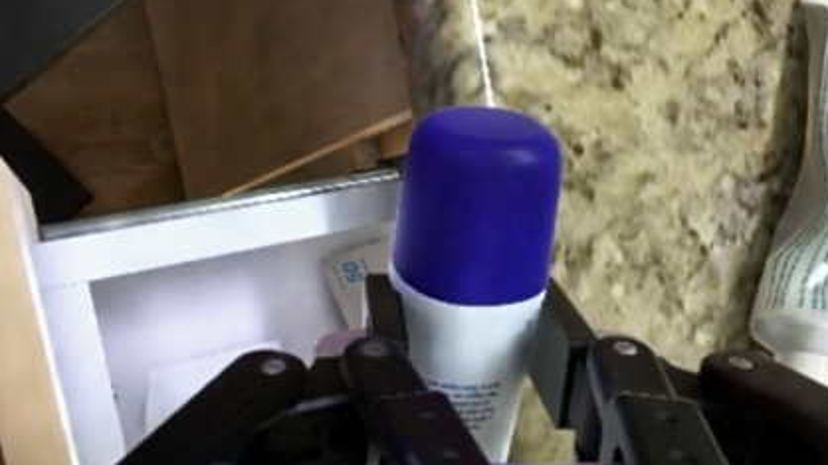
1. Left or right of the gripper: the white toothpaste tube at pixel (817, 252)?
Right.
